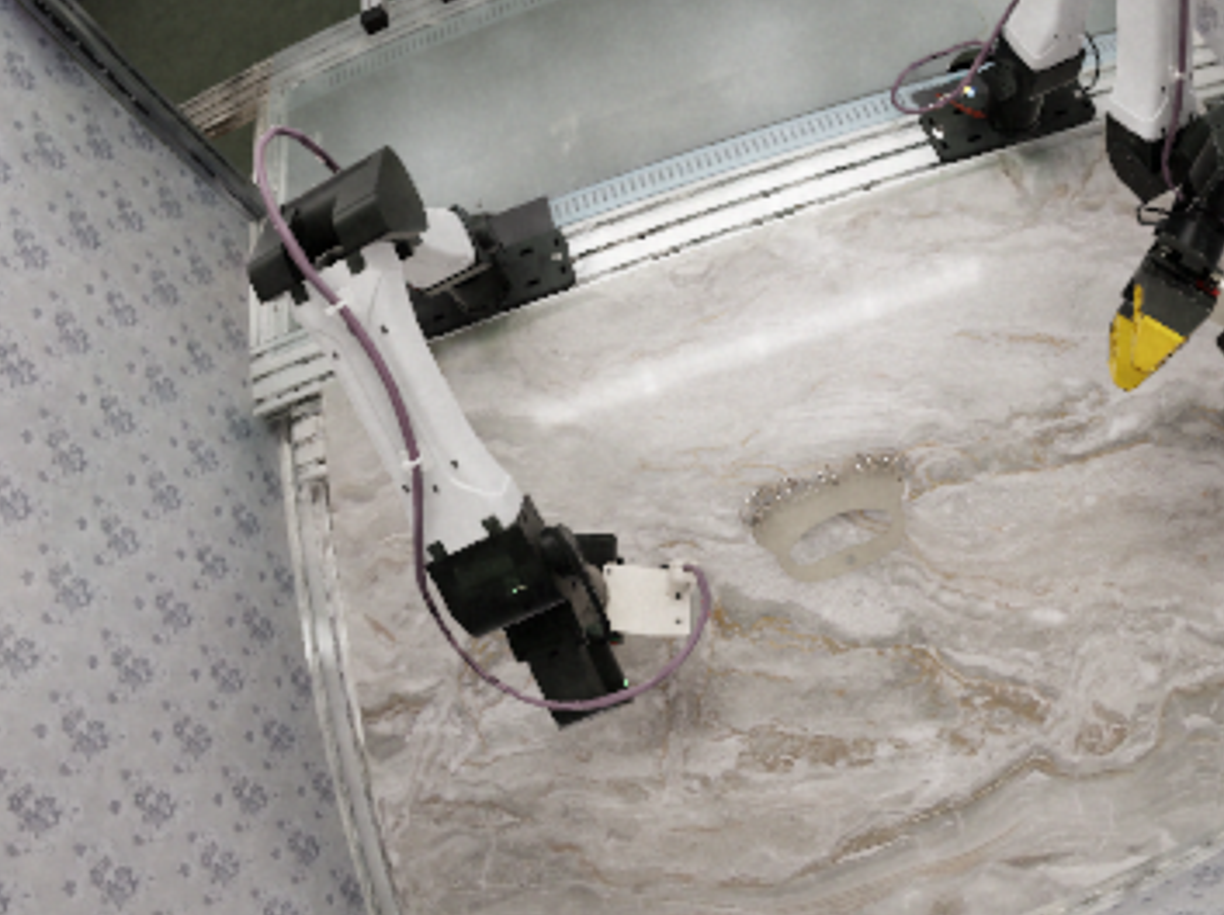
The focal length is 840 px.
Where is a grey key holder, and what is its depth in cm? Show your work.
Pixel: (861, 493)
Edges: (773, 551), (904, 485)
Span in pixels = √((904 − 773)² + (551 − 485)²) = 147 px
Real span ≈ 13.2 cm
Distance = focal length × real span / span in pixels = 840 × 13.2 / 147 = 75.4 cm
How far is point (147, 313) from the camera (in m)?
0.72
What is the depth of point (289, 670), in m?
0.76
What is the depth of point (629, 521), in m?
0.77
